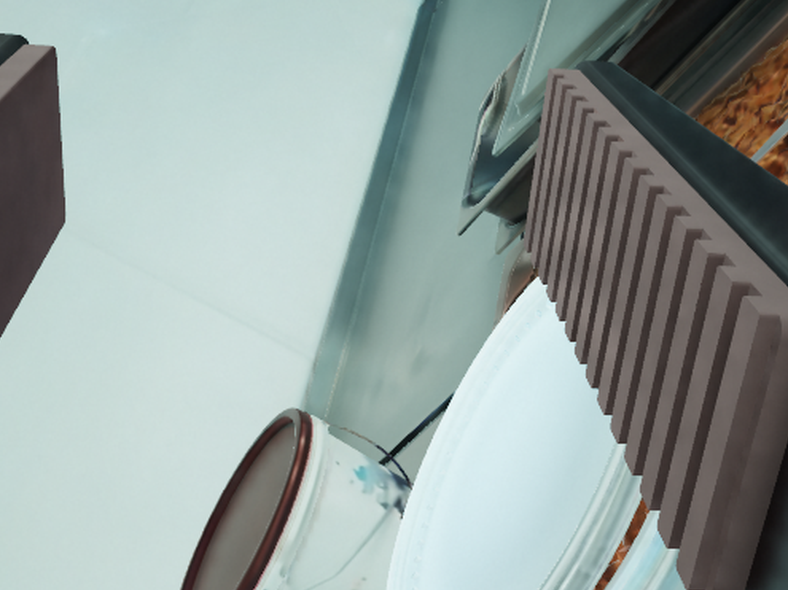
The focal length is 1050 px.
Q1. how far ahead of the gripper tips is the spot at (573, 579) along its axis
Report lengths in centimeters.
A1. 25.2 cm

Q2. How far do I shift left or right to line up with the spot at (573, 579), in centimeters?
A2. right: 11.7 cm

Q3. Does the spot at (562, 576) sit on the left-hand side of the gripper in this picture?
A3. no

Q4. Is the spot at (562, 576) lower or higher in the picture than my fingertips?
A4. lower

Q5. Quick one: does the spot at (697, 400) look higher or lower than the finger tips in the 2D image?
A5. lower

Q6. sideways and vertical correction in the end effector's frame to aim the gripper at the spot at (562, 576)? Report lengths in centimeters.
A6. right: 11.3 cm and down: 27.7 cm

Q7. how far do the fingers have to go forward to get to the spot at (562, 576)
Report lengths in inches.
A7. 9.9 in

